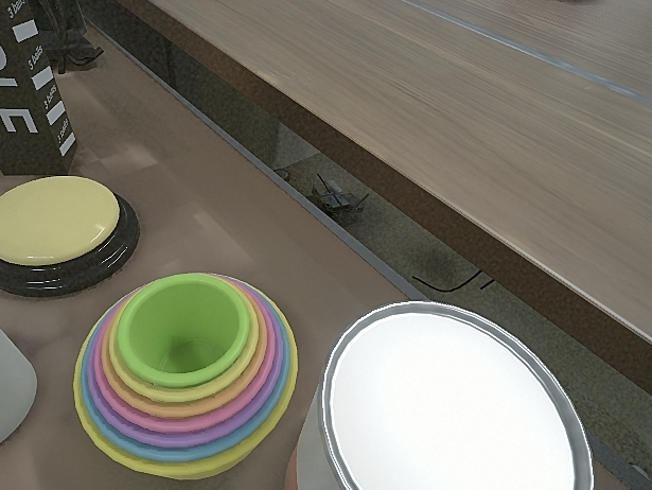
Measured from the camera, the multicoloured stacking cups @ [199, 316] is 16 centimetres away.
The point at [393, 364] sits 11 centimetres from the camera.
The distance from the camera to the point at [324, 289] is 24 centimetres.
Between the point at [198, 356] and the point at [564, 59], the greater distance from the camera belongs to the point at [564, 59].
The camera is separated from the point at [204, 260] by 23 centimetres.
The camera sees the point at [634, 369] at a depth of 19 centimetres.
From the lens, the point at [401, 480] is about 9 centimetres away.
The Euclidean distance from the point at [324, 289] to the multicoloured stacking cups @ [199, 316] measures 9 centimetres.
